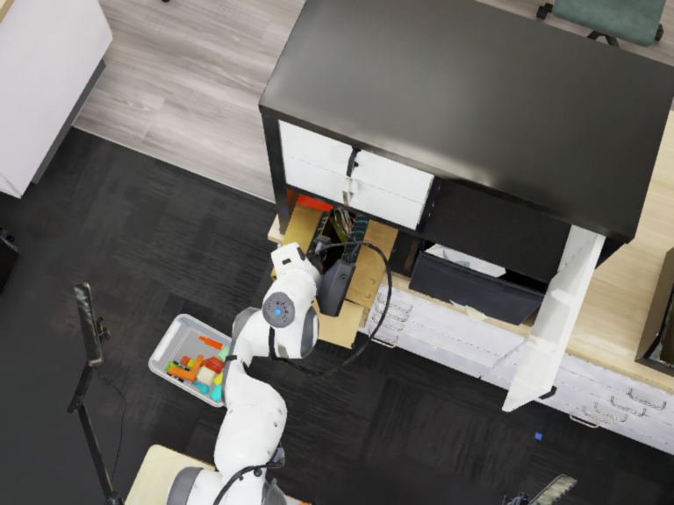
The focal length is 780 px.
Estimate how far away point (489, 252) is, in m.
1.835
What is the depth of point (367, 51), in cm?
157.7
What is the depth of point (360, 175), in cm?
168.1
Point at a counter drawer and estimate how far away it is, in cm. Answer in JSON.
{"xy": [640, 437], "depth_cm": 276.0}
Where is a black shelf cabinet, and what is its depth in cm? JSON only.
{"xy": [350, 97], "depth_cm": 154.3}
